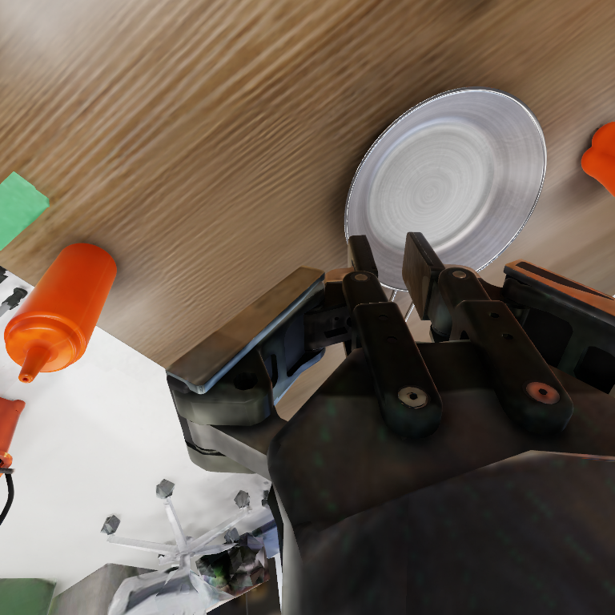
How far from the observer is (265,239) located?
0.264 meters

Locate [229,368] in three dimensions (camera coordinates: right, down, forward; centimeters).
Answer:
(-1.8, 1.4, 8.7)

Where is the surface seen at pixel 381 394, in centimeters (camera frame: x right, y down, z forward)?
(1.5, 1.8, 7.8)

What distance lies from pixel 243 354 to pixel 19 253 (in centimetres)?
22.7

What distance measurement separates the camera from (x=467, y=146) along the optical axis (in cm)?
24.9

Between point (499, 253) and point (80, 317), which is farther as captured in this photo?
point (499, 253)

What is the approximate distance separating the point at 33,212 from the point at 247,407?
0.222 metres

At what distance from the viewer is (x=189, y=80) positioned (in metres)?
0.199

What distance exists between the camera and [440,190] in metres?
0.265

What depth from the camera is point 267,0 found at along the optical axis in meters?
0.185

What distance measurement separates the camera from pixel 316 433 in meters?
0.076

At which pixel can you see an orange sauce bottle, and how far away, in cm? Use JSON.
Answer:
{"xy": [90, 272], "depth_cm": 21.7}

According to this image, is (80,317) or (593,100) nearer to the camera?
(80,317)

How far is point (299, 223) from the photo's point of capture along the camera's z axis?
0.261m

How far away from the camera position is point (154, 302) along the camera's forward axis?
0.278 metres

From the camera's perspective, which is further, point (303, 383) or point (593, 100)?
point (303, 383)

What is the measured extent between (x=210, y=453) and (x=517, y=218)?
266 mm

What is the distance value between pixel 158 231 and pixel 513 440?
0.234 metres
